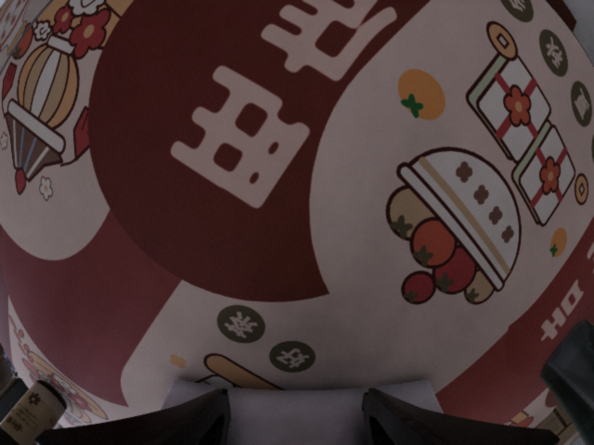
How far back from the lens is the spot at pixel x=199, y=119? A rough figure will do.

8 centimeters.

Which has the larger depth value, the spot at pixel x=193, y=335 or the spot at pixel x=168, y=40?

The spot at pixel x=193, y=335.

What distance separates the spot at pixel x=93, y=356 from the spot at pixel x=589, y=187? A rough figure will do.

31 centimeters.

